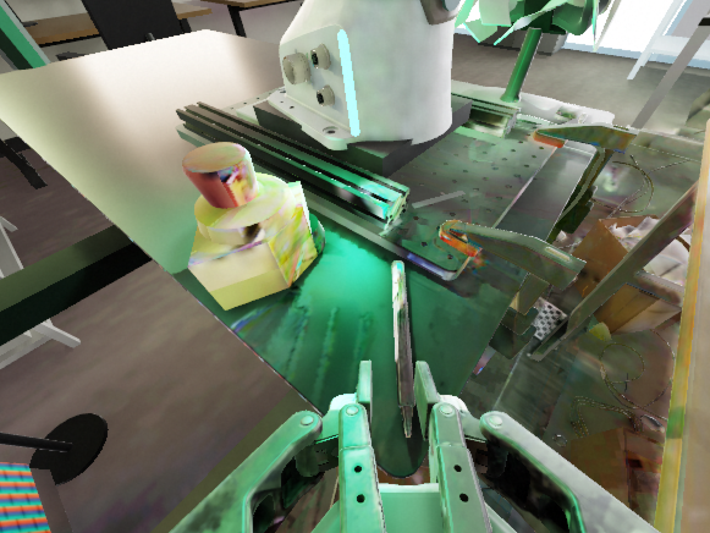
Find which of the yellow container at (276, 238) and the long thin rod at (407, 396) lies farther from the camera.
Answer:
yellow container
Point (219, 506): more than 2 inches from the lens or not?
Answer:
Yes.
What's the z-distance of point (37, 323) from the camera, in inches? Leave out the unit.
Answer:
11.8
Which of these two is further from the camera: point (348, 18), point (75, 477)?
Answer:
point (75, 477)
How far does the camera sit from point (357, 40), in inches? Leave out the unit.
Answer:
8.9
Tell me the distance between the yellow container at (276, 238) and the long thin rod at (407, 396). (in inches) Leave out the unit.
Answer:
5.4
